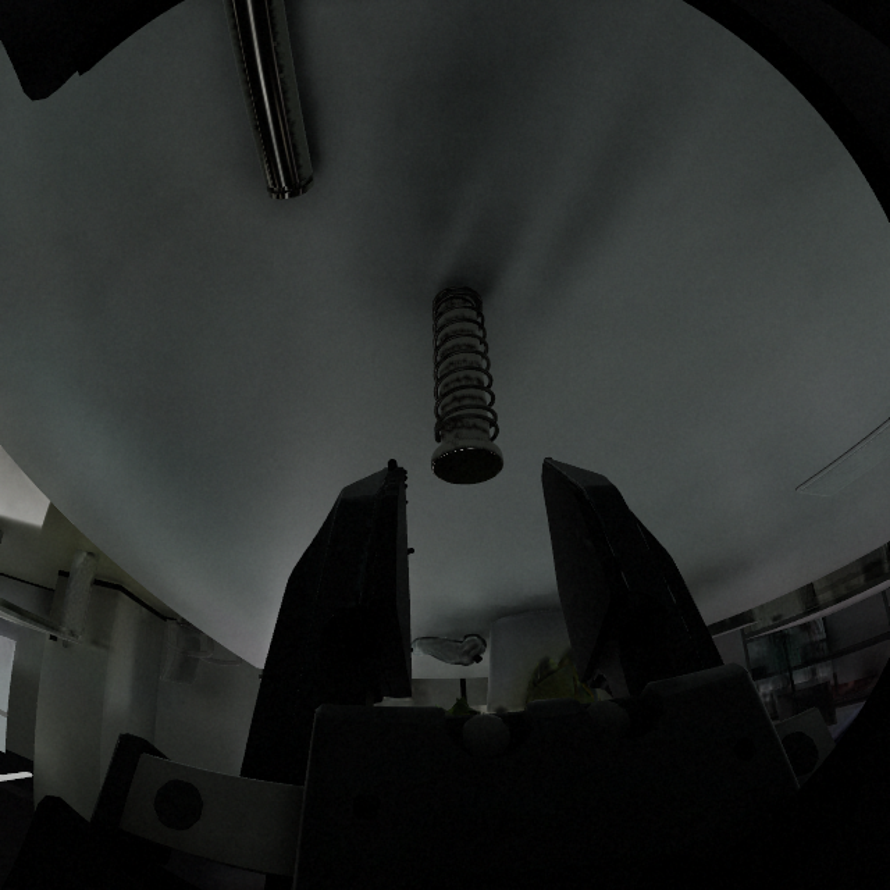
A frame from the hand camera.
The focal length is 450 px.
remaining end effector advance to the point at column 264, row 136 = 1.0 cm.
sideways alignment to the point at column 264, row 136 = Left 4.5 cm.
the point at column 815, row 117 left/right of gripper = Right.
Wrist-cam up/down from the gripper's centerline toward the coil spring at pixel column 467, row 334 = Up.
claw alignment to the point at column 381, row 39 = Left 1.9 cm, then up 10.2 cm.
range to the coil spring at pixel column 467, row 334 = 11.6 cm.
